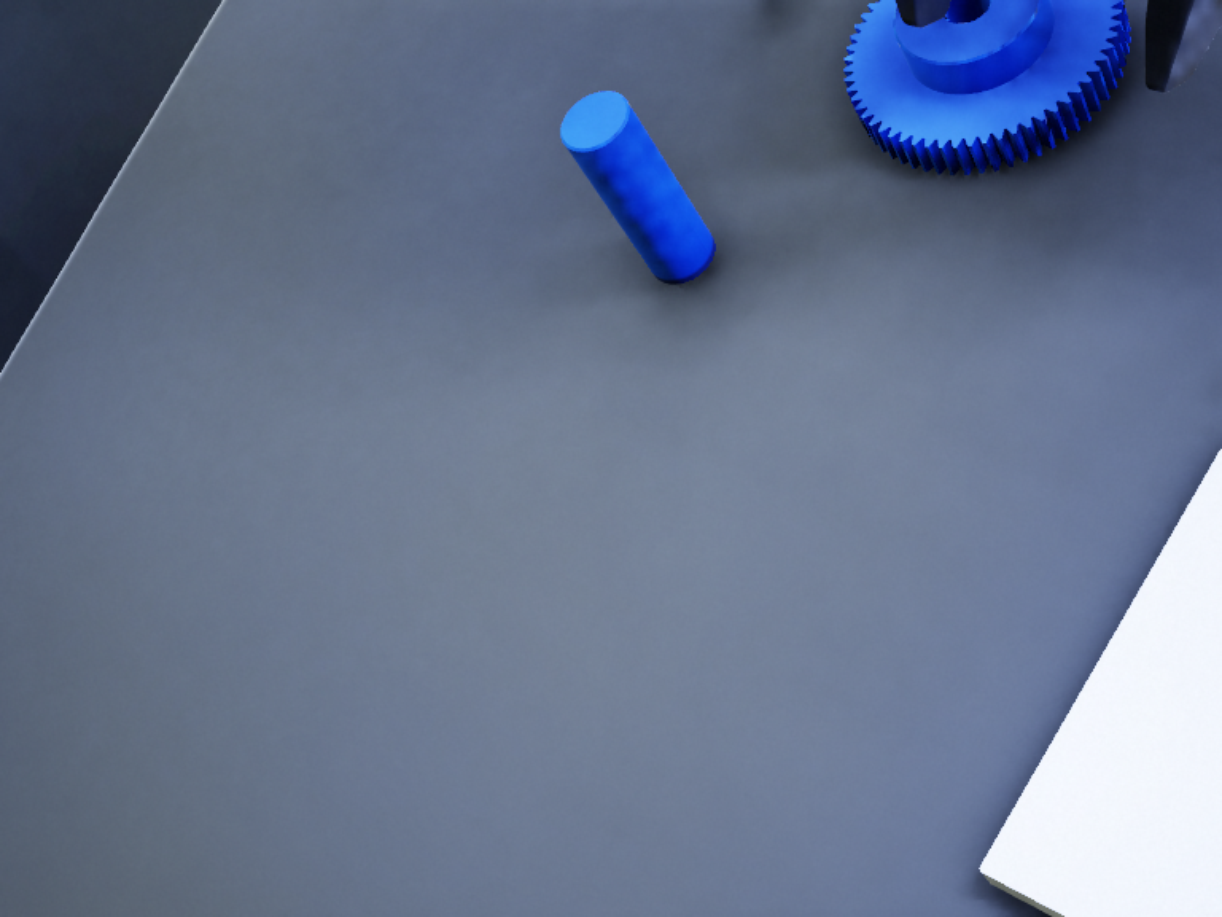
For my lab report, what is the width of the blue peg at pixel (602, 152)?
roughly 1.6 cm
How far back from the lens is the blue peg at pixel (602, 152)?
Maybe 39.9 cm.
